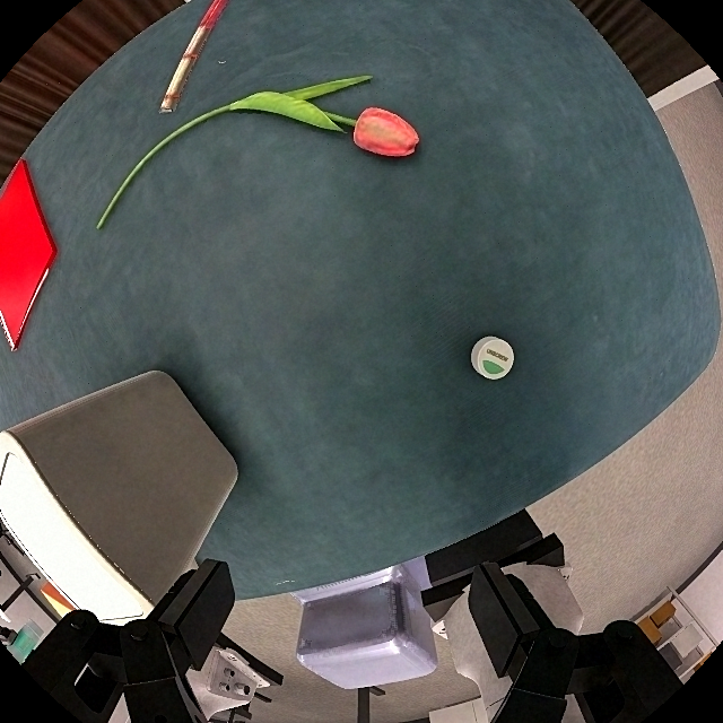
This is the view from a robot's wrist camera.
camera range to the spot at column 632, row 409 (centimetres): 24.6
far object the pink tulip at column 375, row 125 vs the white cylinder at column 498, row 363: white cylinder
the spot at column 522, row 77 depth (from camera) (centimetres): 18.1
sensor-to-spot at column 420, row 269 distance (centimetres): 22.3
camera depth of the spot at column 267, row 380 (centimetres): 24.1
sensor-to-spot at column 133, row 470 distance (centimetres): 14.7
